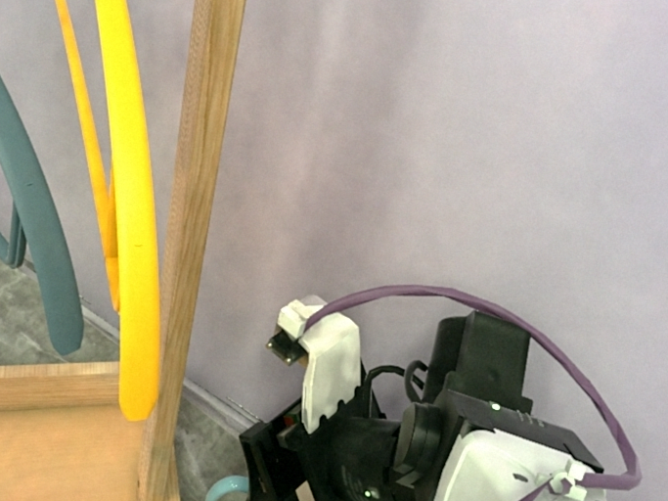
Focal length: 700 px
Operator: which is nearer, the yellow hanger at <136, 289> or the point at <554, 62>
Return JSON.
Robot: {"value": "yellow hanger at <136, 289>"}
Operator: What is the distance between the camera and the point at <422, 272>? I need it in mm. Return JSON.
Robot: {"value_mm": 534}
Operator: Could you estimate how far the point at <524, 207> is from the camera? I need it in mm. Return JSON.
Robot: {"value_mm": 473}
Operator: So how far away from us is the point at <27, 203> in this picture? I need it in mm. Return JSON.
Robot: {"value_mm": 200}
